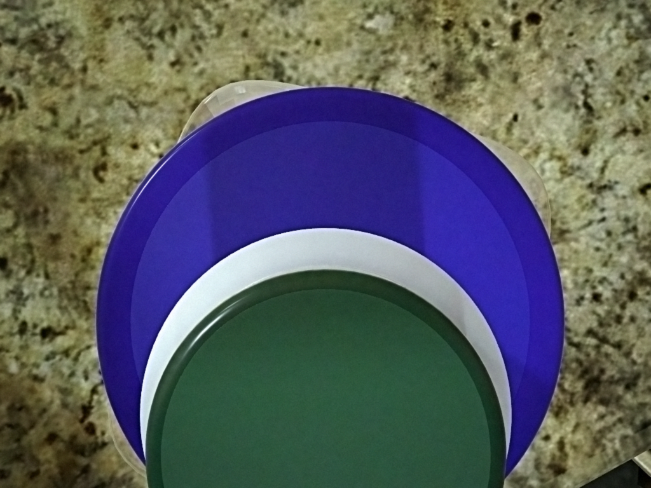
Between pixel x=376, y=0 and pixel x=399, y=411, how far is it, in cm? Approx. 31.5 centimetres.
Determine whether pixel x=630, y=445 is located at a distance greater than 28 centimetres from the camera. Yes.
Depth-wise, how much farther is pixel x=620, y=431 than pixel x=168, y=396, in cm? Approx. 27.6 centimetres.
From the camera, how far is pixel x=427, y=406, in cm? Approx. 8.1 centimetres.
Taking 60 centimetres as the threshold, is pixel x=376, y=0 beyond it from the camera? No.
how far away is pixel x=399, y=411 from the camera in this shot
(in cm) Approx. 8.1 centimetres.
distance from pixel x=630, y=445 to pixel x=620, y=431, in cm? Approx. 0.8 centimetres.
I need the actual distance from pixel x=427, y=406 to pixel x=360, y=113, not the on-screen one. (in cm) Approx. 11.9 centimetres.
